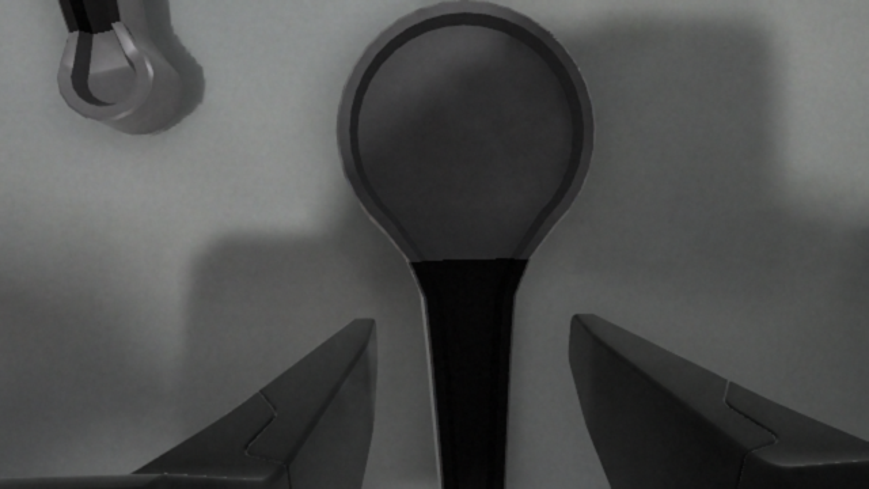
Tell me the sideways offset of the spoon-shaped metal rod at <504, 106> relative to the end effector. Answer: 0.3 inches to the right
Along the approach direction, how far is the spoon-shaped metal rod at <504, 106> past the fingertips? Answer: 1.0 inches
Could you tell me how far to the left or right the spot at <114, 18> is from the fingers? Answer: 2.9 inches to the left
How far up or down in the gripper frame must the TCP shift to be aligned with the spoon-shaped metal rod at <504, 106>? Answer: 1.7 inches up
Which way and how far, horizontally and vertically, to line the fingers up with the spot at <479, 137>? Answer: 0.1 inches to the right, then 1.4 inches up
In this wrist-cam shot, should you move up or down to point straight at the spot at <114, 18>? Answer: Up
